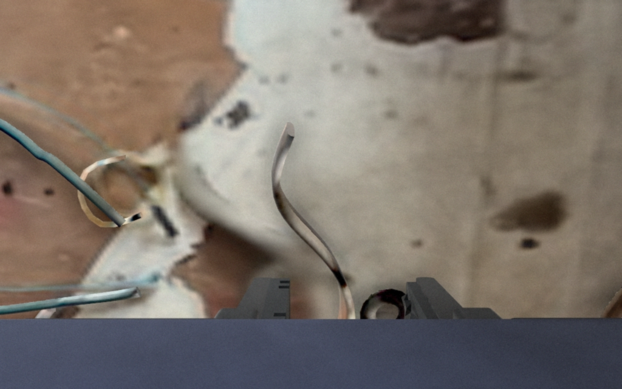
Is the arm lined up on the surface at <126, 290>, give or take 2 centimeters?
No.
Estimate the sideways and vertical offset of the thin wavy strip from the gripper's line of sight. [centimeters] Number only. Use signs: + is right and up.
(-0.8, 1.4)
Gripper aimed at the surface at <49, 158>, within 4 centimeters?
No.
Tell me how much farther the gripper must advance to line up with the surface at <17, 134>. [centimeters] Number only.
1.9
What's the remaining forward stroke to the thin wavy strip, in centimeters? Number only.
1.8
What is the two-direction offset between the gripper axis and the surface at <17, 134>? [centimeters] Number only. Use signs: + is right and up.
(-7.3, 3.6)
